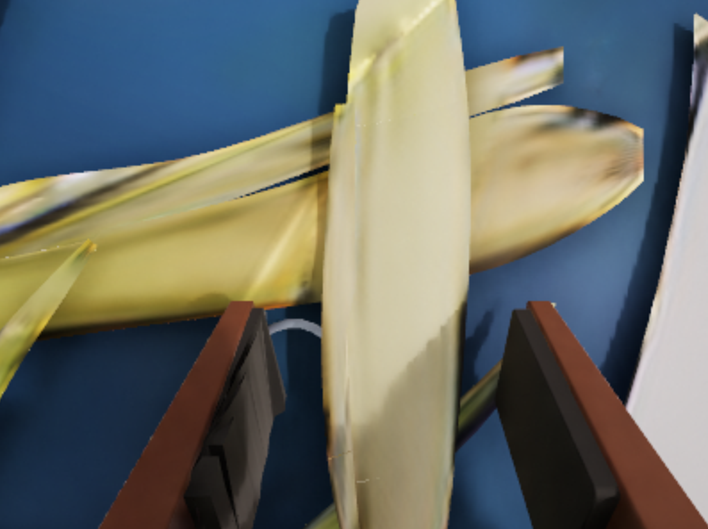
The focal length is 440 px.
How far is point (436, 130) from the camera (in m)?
0.097
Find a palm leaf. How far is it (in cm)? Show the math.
Pixel: (387, 141)
Opposite edges: (324, 260), (468, 266)
Size in the image = sqrt((468 - 324)**2 + (266 - 260)**2) = 144 px
Physical size ~ 3.1 cm
Distance from the camera = focal length * physical size / size in the image = 440 * 3.1 / 144 = 9.5 cm
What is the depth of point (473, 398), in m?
0.097
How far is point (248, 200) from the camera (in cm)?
10.1
